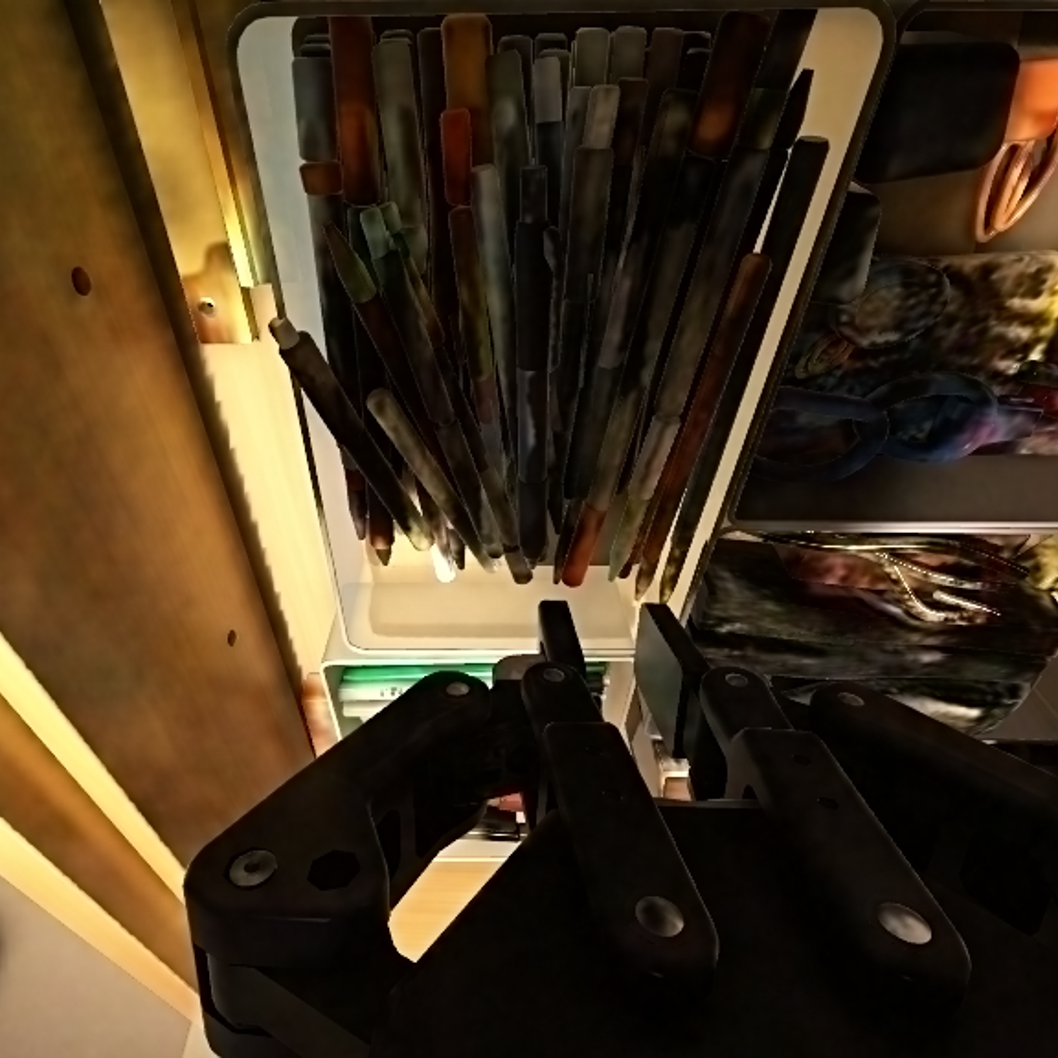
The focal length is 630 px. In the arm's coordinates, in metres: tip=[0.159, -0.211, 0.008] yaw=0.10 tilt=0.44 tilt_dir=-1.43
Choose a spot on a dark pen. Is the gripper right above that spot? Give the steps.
Dark pen: pixel (801, 184)
Spot straight below the gripper: (565, 453)
Error right in the picture ≈ 0.049 m
Error up in the picture ≈ 0.091 m
Picture right, in the arm's axes = (cos(yaw), sin(yaw)) = (cos(0.10), sin(0.10)) = (0.995, 0.100)
Picture up, in the arm's axes = (-sin(yaw), cos(yaw)) = (-0.100, 0.995)
Move = error right × picture right + error up × picture up = 0.049 × (0.995, 0.100) + 0.091 × (-0.100, 0.995) = (0.040, 0.095) m
New position = tip + move = (0.159, -0.211) + (0.040, 0.095) = (0.199, -0.116) m
Length of the move = √(0.040² + 0.095²) = 0.103 m
Lined up (within 0.02 m)? 0.103 ≥ 0.02, so no
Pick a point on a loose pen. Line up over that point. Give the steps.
Loose pen: pixel (691, 320)
Spot straight below the gripper: (565, 453)
Error right in the picture ≈ 0.032 m
Error up in the picture ≈ 0.052 m
Picture right, in the arm's axes = (cos(yaw), sin(yaw)) = (cos(0.10), sin(0.10)) = (0.995, 0.100)
Picture up, in the arm's axes = (-sin(yaw), cos(yaw)) = (-0.100, 0.995)
Move = error right × picture right + error up × picture up = 0.032 × (0.995, 0.100) + 0.052 × (-0.100, 0.995) = (0.027, 0.055) m
New position = tip + move = (0.159, -0.211) + (0.027, 0.055) = (0.186, -0.156) m
Length of the move = √(0.027² + 0.055²) = 0.061 m
Lined up before moving (within 0.02 m)? 0.061 ≥ 0.02, so no
